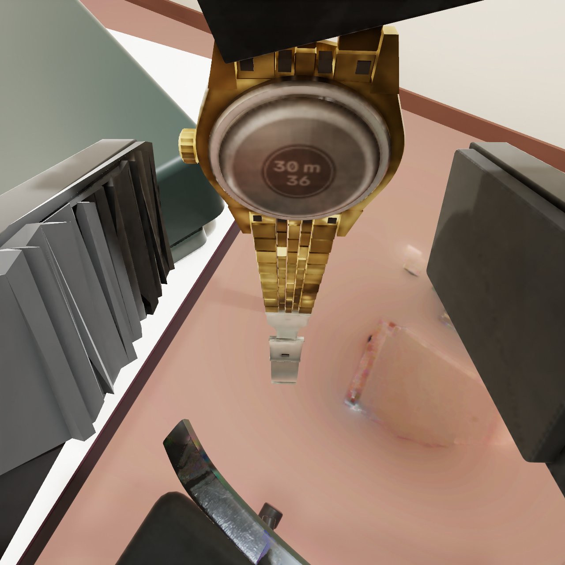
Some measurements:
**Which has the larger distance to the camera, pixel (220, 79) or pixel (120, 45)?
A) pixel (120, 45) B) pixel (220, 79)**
A)

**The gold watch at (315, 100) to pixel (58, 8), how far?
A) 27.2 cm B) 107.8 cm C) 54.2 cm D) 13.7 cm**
C)

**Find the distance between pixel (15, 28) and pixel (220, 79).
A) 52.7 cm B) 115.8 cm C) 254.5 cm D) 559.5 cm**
A)

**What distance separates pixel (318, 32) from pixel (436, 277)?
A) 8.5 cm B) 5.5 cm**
B)

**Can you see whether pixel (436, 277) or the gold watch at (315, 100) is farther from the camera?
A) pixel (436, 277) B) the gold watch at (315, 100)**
A)

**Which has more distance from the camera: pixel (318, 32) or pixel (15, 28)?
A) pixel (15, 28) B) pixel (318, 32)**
A)

